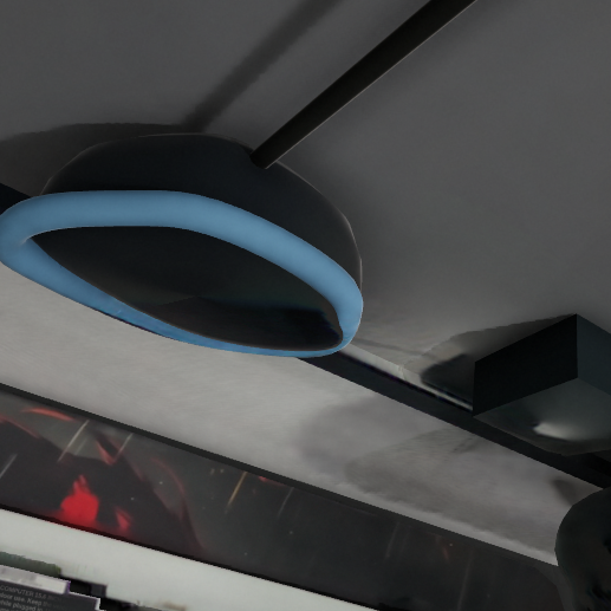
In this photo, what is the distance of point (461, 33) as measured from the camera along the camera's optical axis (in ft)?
0.40

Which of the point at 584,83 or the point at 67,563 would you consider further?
the point at 67,563

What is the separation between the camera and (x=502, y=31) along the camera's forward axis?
0.12 meters

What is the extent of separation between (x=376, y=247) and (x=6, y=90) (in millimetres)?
89

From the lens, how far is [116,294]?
0.16 metres

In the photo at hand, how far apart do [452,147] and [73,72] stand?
74mm

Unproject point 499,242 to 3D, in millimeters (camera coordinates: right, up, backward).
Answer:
(44, 14, -172)

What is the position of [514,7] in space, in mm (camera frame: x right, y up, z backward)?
(32, 46, -116)

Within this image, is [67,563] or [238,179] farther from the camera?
[67,563]

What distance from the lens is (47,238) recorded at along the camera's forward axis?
0.14 m

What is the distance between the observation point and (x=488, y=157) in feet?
0.48

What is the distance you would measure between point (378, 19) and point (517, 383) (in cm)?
12.0

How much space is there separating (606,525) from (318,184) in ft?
0.46

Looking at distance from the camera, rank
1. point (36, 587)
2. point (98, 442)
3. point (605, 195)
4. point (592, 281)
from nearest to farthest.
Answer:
1. point (605, 195)
2. point (592, 281)
3. point (36, 587)
4. point (98, 442)

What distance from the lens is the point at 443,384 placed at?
25.1 cm

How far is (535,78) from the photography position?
0.419 feet

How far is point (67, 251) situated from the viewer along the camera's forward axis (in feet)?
0.46
